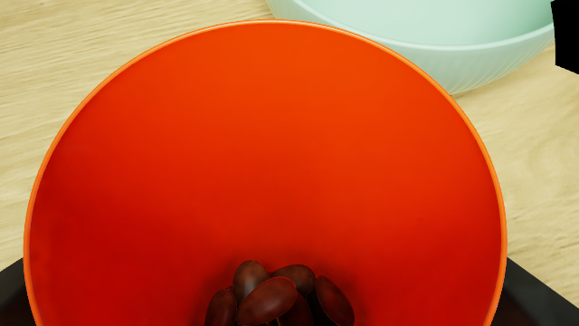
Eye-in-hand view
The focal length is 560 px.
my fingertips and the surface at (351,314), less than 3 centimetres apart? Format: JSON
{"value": false}
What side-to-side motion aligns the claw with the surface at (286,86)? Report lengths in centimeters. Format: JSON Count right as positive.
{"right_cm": 0.4}
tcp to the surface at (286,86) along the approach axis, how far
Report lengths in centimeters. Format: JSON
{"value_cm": 2.3}
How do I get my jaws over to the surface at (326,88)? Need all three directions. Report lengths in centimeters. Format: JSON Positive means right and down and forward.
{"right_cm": 1.3, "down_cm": -3.2, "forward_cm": 2.1}
